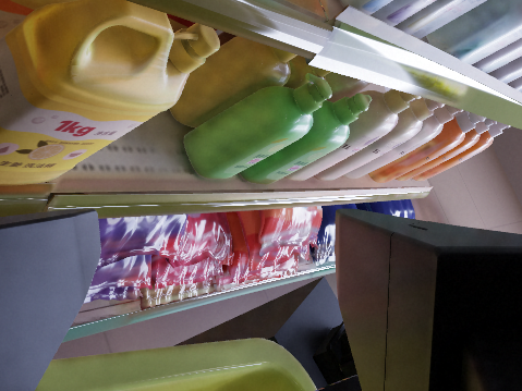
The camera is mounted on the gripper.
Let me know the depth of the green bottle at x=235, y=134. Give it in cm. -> 92.0 cm.
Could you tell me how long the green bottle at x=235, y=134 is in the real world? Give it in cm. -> 15.0 cm.
